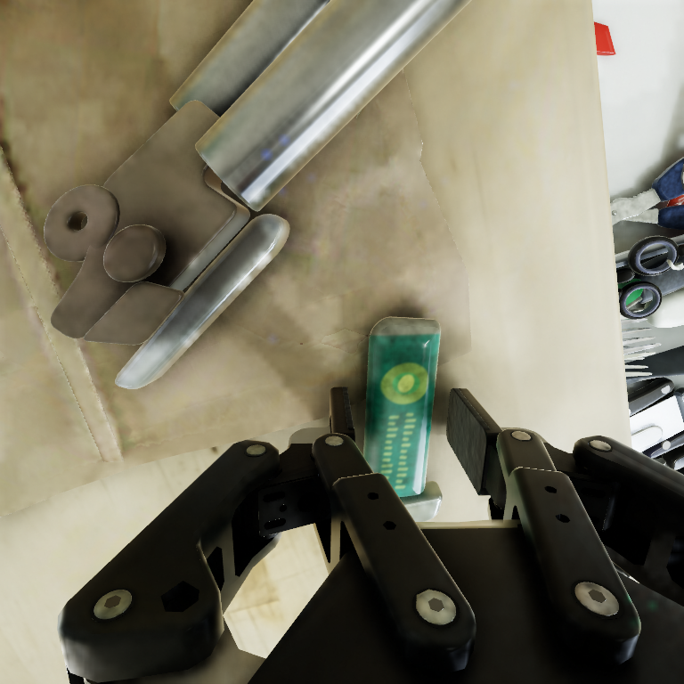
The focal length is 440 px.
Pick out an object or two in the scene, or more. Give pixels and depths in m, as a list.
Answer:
- blue handled scissors (633, 211): 0.331 m
- metal utensil (285, 81): 0.098 m
- green lighter (415, 369): 0.149 m
- dark handled small scissors (630, 274): 0.304 m

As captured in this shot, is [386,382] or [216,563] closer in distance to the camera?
[216,563]

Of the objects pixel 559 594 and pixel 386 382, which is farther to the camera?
pixel 386 382

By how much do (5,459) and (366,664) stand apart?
16.3 centimetres

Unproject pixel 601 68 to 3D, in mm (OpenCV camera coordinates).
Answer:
(188, -198, 317)

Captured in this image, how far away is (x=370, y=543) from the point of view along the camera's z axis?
7.8 centimetres

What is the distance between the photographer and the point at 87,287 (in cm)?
11.7

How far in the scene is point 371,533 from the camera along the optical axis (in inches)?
3.13

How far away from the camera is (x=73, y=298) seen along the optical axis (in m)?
0.118

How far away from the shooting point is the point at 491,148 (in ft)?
0.468

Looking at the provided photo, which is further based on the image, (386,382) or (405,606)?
(386,382)

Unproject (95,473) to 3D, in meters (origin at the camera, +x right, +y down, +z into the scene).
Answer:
(-0.094, 0.050, 0.166)

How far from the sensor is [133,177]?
0.114 meters

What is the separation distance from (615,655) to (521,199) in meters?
0.129

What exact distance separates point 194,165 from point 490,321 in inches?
4.34

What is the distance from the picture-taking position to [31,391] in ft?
0.512

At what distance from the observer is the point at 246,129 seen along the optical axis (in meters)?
0.100

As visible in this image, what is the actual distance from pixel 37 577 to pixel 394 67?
22.6 cm
